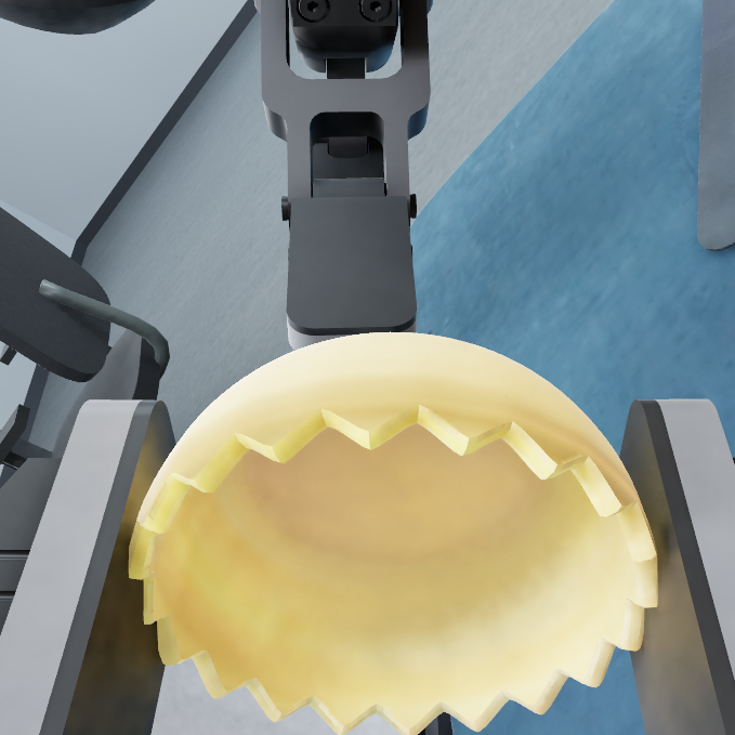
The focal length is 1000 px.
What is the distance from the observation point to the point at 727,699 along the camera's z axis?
70mm

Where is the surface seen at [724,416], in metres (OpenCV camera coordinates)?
(0.155, 0.021, 0.430)

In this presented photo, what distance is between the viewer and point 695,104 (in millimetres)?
552

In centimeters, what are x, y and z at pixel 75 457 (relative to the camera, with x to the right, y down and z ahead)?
(-2.5, 0.8, 8.8)

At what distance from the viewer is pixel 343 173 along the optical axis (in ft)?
0.76

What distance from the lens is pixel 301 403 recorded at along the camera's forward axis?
3.01 inches

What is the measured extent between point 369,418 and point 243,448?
0.036 feet

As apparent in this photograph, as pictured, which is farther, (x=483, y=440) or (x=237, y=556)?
(x=237, y=556)

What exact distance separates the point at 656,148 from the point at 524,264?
10.8 centimetres

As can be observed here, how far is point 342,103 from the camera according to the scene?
7.93 inches

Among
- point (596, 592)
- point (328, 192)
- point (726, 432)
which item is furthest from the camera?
point (726, 432)

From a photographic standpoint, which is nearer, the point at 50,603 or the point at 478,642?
the point at 50,603

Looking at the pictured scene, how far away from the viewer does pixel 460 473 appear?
100 mm

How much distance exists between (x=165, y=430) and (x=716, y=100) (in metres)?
0.51

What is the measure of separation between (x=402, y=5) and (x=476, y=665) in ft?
0.48

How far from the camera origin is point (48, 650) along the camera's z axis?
0.245 feet

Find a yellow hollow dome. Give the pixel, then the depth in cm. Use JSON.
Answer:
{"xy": [327, 564], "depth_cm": 11.0}

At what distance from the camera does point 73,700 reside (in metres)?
0.07
